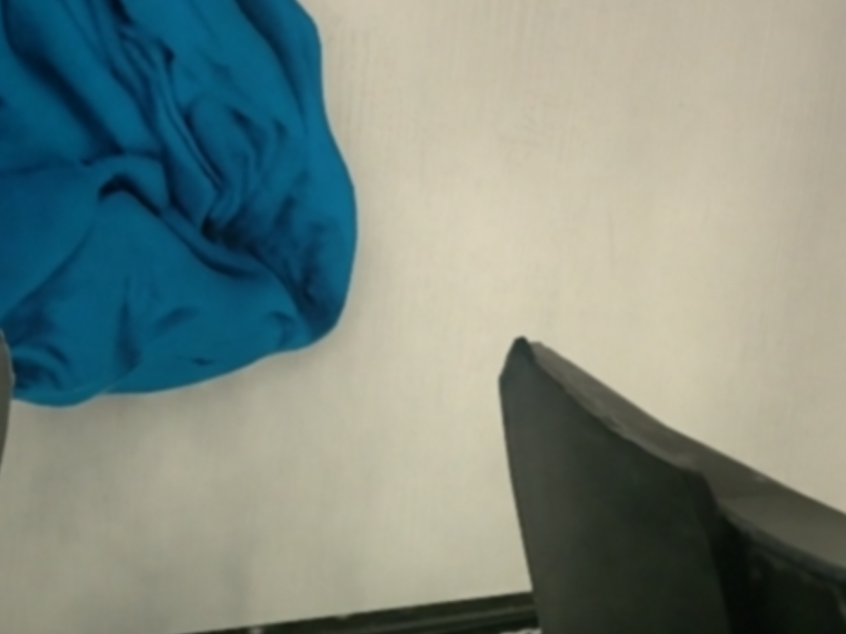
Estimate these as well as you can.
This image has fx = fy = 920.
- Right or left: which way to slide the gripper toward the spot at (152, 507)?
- left
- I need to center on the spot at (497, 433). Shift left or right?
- right
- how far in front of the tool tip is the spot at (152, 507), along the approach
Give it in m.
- 0.057 m
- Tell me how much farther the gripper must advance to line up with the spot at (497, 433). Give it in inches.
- 4.4 in
